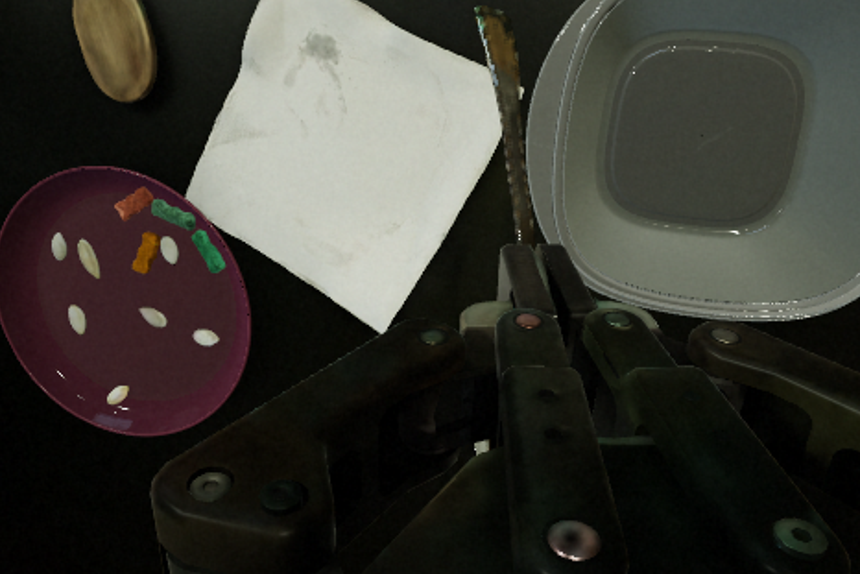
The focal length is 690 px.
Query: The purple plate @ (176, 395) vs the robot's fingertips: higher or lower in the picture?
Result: Lower.
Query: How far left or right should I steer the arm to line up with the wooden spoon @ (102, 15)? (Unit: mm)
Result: left 213
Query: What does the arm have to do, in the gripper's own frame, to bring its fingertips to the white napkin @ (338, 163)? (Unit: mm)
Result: left 72, down 46 and forward 261
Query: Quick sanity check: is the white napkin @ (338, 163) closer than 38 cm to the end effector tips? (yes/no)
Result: Yes.
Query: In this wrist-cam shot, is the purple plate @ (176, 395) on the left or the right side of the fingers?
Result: left
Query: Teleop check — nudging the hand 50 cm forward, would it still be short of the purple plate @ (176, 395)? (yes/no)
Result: No.
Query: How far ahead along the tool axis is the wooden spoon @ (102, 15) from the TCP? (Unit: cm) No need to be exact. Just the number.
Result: 30
